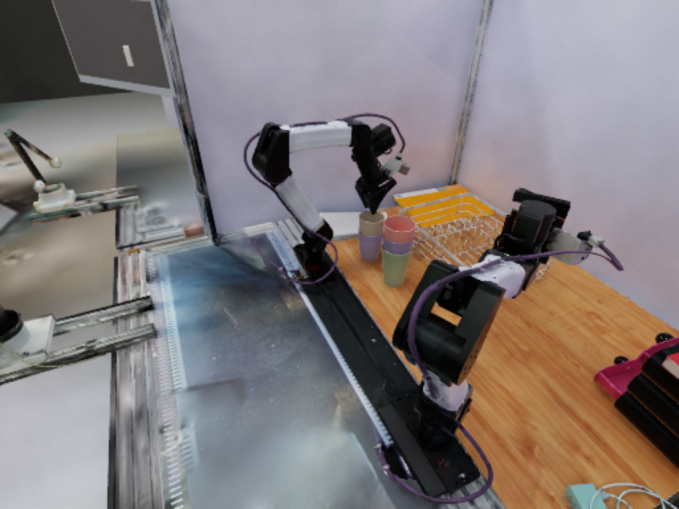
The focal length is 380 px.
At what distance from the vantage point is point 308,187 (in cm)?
139.1

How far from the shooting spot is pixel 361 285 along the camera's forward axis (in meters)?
1.119

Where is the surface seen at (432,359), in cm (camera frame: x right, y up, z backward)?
(10.9, -12.3, -44.2)

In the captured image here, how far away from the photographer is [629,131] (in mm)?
1002

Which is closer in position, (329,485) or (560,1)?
(329,485)

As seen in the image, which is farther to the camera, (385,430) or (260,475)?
(385,430)

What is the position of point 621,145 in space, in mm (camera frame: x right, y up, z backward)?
(766, 297, -1027)

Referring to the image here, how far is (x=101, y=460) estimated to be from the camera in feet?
4.739

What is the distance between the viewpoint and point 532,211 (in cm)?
62.2

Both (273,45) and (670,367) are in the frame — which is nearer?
(670,367)

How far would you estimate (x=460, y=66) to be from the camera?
139.1cm

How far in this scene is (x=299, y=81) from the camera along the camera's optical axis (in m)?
1.173

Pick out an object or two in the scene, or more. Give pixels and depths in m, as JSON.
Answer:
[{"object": "pink cup", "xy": [393, 232], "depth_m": 0.991}, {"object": "light purple cup", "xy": [365, 249], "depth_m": 1.178}, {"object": "green cup", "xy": [398, 271], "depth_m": 1.065}, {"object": "usb charger", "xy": [584, 500], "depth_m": 0.634}]

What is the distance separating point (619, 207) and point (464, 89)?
703 mm

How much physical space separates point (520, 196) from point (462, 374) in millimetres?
455

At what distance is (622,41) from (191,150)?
1193mm

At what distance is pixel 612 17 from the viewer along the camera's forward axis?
97.4cm

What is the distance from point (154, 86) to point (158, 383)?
713 mm
